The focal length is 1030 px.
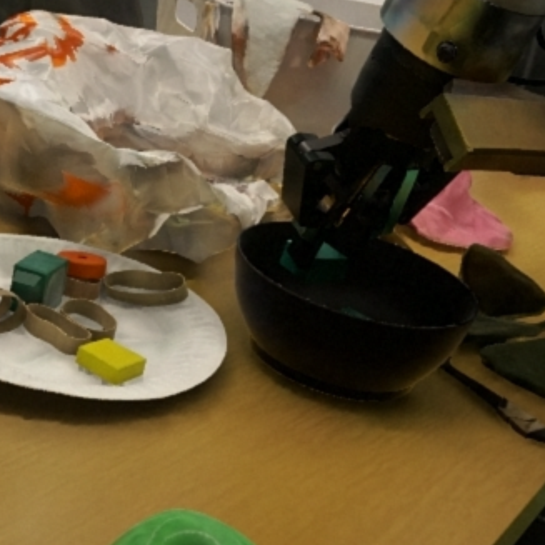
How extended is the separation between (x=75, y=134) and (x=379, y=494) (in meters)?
0.33

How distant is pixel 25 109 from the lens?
746 millimetres

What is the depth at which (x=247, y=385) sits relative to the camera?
0.66 metres

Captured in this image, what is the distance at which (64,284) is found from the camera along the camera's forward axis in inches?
27.19

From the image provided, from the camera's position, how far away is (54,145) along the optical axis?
29.06 inches

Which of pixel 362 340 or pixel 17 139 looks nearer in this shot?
pixel 362 340

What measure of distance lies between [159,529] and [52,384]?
0.21 meters

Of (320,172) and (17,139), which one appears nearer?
(320,172)

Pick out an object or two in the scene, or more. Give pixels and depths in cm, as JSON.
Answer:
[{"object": "green block", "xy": [319, 270], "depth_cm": 71.3}, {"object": "wide rubber band", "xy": [42, 322], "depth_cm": 64.1}]

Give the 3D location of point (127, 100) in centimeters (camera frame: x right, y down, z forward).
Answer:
(-13.5, -16.0, 95.6)

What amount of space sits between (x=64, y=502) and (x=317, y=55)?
772 mm

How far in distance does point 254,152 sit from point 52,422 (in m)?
0.47

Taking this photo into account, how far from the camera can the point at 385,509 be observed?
0.57 metres

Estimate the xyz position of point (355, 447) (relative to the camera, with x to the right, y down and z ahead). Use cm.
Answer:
(5.0, 10.4, 62.3)

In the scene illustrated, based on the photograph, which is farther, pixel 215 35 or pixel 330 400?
pixel 215 35

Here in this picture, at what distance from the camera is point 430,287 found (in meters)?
0.77

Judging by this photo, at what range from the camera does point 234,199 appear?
0.79m

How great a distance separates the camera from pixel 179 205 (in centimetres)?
74.6
